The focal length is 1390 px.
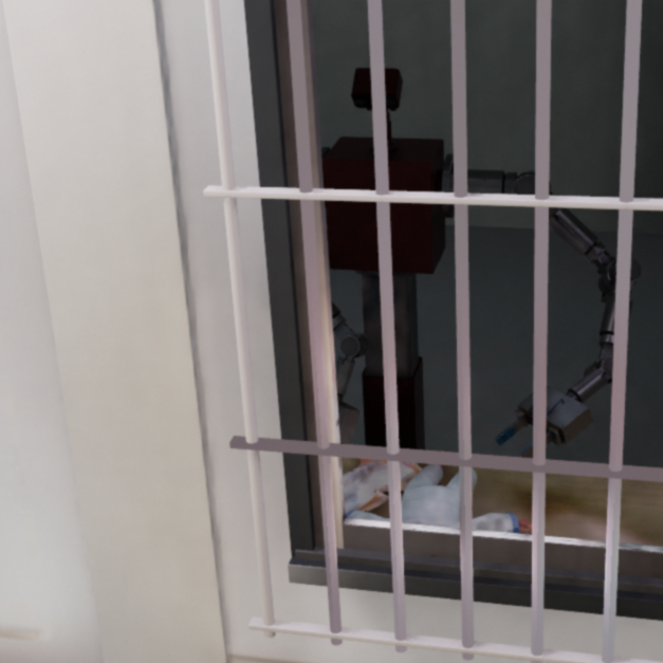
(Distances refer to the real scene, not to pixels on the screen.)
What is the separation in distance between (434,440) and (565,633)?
2.447 metres

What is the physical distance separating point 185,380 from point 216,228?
0.301 m

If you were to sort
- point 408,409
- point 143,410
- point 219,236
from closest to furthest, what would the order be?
1. point 219,236
2. point 143,410
3. point 408,409

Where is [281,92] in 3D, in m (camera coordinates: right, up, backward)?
(-0.076, 0.364, -2.127)

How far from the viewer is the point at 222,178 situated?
208.0 cm

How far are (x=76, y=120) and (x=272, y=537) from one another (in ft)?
2.788

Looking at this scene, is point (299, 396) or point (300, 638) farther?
point (300, 638)

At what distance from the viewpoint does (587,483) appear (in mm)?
3255

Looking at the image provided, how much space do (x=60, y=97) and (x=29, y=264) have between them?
0.329m

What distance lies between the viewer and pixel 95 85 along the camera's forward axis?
2.290 meters

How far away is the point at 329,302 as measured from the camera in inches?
89.49

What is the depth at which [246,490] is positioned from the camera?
257.4cm

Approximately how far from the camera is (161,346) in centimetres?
247.6

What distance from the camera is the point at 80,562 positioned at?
2.750m

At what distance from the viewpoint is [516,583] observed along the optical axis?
2.370 m

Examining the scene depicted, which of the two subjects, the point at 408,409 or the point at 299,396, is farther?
the point at 408,409

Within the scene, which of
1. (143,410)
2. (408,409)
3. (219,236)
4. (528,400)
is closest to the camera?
(219,236)

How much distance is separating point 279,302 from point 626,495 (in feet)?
4.190

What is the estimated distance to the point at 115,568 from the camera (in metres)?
2.722

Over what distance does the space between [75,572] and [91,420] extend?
0.367 metres

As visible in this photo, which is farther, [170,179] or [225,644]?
[225,644]

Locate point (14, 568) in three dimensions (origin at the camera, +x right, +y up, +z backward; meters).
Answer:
(-0.637, -0.476, -2.801)

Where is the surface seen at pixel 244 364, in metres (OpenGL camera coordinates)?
(-0.137, -0.052, -2.208)
